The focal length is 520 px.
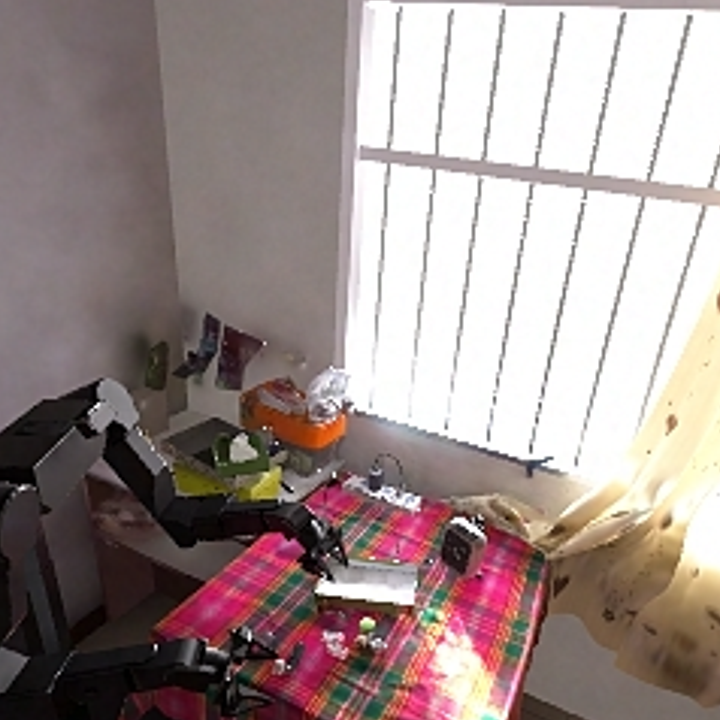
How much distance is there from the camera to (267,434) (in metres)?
1.747

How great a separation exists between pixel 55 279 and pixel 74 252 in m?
0.100

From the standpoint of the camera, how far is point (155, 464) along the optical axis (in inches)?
53.04

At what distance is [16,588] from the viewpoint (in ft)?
3.168

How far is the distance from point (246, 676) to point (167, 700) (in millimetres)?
276

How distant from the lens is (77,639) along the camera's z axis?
6.803ft

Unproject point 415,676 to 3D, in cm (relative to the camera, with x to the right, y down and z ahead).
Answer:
(14.7, 71.6, 108.8)

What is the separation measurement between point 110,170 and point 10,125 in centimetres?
28.2

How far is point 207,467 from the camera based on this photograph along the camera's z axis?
1.638 m

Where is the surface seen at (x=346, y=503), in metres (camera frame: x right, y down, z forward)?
(-0.002, 0.493, 1.688)

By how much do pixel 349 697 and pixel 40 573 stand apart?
73.8 centimetres

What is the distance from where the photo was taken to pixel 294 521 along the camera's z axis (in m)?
1.263

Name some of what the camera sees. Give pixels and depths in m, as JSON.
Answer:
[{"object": "patterned flat carton", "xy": [176, 443], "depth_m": 1.825}]

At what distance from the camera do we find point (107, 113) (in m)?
1.787

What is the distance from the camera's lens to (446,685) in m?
1.064
